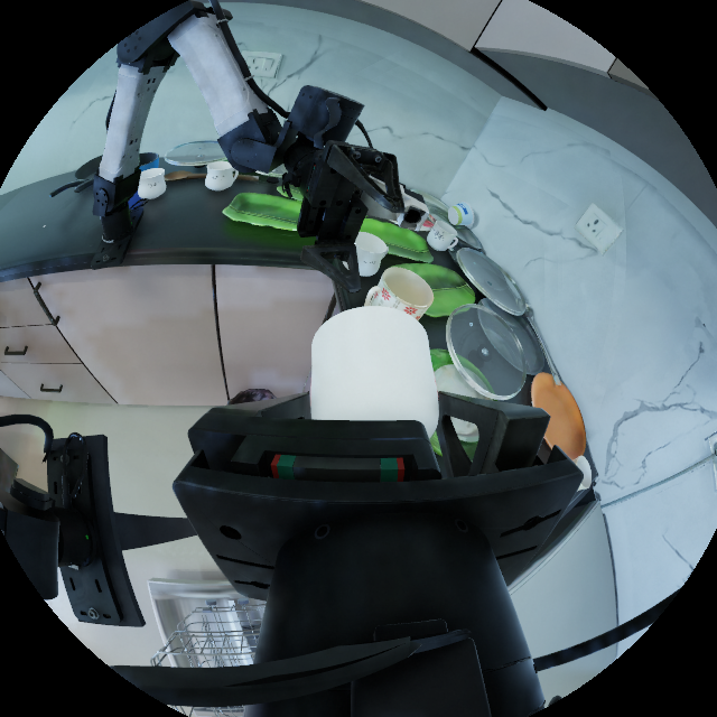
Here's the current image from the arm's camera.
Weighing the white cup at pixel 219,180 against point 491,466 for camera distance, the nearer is point 491,466.
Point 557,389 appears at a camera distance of 21.2 inches.
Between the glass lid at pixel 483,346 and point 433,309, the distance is 4.7 inches.
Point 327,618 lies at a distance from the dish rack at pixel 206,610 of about 33.2 inches.
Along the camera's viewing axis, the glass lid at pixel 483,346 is 18.3 inches out.
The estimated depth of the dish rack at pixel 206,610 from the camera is 16.6 inches.
